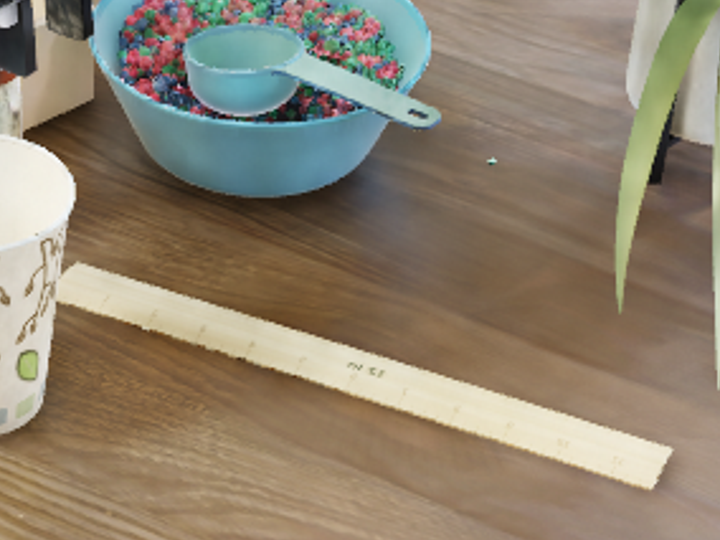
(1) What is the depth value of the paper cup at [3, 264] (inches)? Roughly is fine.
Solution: 38
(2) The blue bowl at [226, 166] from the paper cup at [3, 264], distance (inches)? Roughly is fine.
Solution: 9
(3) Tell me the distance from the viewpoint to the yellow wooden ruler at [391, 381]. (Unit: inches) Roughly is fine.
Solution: 43
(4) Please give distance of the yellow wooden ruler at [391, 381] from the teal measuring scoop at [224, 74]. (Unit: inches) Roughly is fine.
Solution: 7
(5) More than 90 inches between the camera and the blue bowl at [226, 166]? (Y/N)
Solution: N.
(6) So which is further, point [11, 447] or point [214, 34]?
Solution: point [214, 34]
